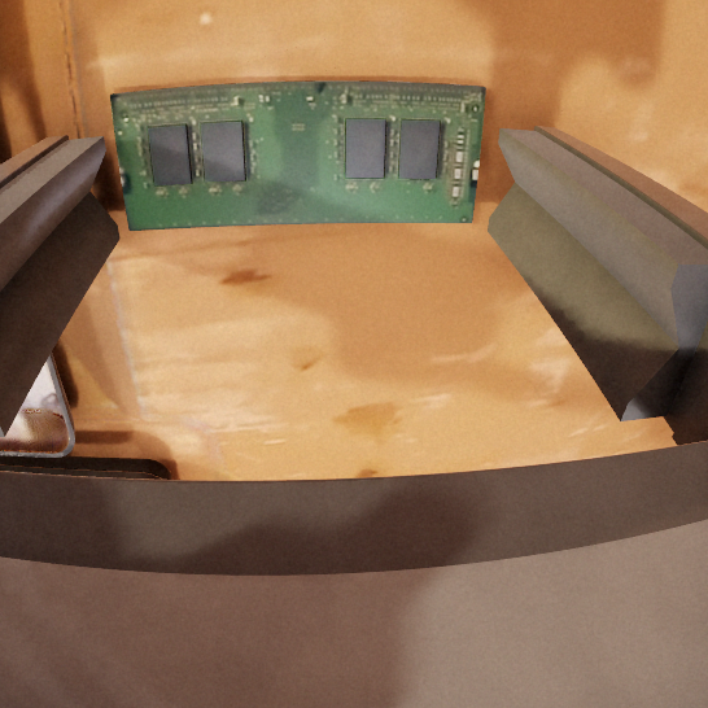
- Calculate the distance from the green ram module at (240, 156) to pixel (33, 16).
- 5.0 cm
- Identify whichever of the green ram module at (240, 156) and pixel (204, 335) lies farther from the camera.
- pixel (204, 335)
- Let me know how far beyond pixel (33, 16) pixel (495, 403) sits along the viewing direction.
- 6.9 cm
